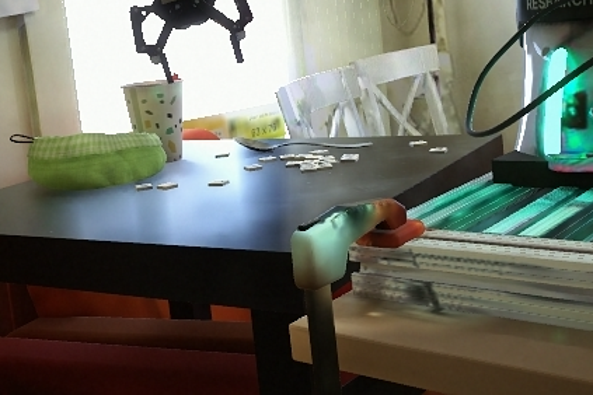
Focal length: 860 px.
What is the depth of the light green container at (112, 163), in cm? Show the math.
Actual span ≈ 17.0 cm
Opposite edges: (28, 163), (166, 158)
Span in the image = √((166 − 28)² + (163 − 158)²) = 138 px
Depth = focal length × actual span / span in the image = 860 × 17.0 / 138 = 105.9 cm
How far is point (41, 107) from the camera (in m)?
1.536
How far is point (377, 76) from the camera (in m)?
2.718
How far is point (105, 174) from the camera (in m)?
1.021
